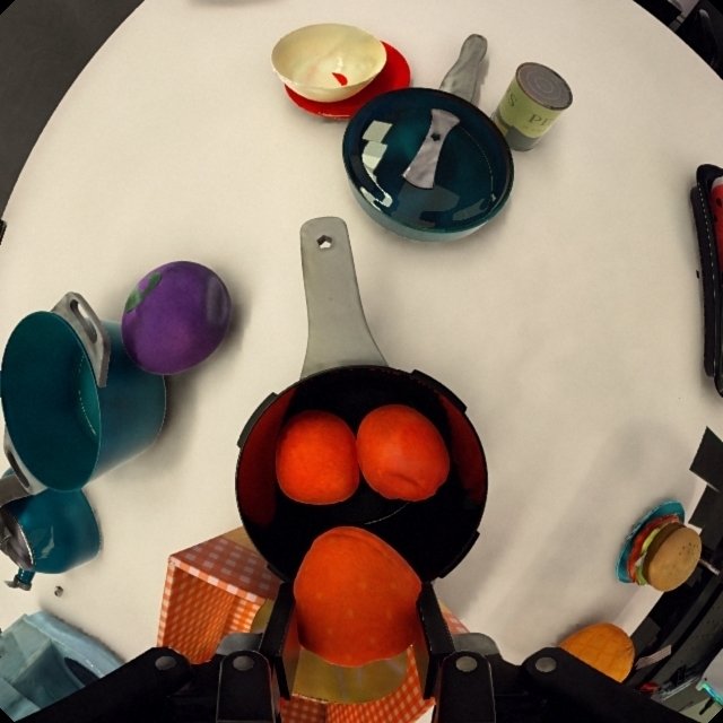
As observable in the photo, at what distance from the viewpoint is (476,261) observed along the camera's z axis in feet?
0.72

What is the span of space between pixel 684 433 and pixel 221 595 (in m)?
0.43

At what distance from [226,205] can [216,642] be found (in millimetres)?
370

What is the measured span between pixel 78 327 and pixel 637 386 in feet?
1.31

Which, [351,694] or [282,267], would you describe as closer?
[351,694]

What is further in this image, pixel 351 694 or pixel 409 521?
pixel 409 521

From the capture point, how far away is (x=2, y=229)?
21.2cm

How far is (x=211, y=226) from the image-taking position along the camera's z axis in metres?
0.22

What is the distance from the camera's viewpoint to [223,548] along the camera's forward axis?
6.60 inches

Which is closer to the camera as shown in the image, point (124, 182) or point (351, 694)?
point (351, 694)

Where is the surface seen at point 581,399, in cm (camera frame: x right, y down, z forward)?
(16.8, 2.9, 22.6)

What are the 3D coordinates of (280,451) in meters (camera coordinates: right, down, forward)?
(-0.042, 0.046, 0.171)

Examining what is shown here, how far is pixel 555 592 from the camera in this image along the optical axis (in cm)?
23.7

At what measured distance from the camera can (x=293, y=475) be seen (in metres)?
0.17

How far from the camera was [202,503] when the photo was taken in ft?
0.76

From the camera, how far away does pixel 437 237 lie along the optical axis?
20.2 centimetres

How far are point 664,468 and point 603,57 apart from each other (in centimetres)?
44.1
